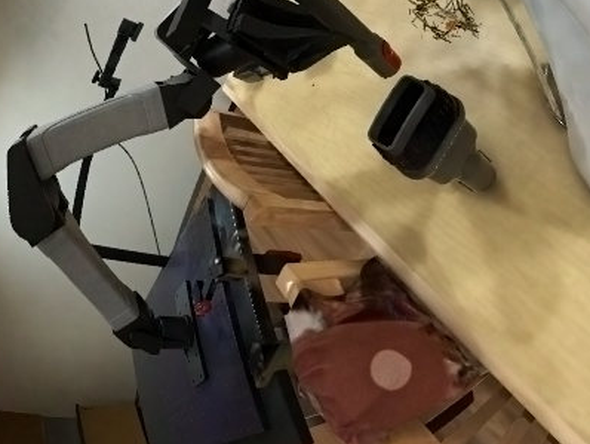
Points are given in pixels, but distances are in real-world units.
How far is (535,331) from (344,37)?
0.35 meters

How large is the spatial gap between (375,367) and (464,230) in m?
0.17

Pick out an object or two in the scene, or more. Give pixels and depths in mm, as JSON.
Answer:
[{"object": "wire towel holder", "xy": [512, 14], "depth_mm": 144}, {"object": "red cloth", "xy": [350, 366], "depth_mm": 257}]

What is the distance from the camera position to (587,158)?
0.19 metres

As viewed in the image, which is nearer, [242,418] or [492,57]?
[492,57]

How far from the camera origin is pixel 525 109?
0.28 m

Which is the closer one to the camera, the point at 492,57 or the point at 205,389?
the point at 492,57

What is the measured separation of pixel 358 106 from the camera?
0.47 metres

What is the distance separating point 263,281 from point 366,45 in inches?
65.27

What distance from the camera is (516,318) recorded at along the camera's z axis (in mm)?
259

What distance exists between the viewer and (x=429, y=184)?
14.21 inches

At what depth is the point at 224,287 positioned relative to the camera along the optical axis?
53.0 cm

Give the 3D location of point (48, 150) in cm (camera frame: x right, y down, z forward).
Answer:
(-29.9, -7.8, 32.3)

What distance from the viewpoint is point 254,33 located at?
299mm

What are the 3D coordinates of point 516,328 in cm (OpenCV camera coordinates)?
(20.5, 10.5, 25.7)

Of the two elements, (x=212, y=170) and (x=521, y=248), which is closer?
(x=521, y=248)

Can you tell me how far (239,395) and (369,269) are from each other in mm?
275

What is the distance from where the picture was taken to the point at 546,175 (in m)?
0.26
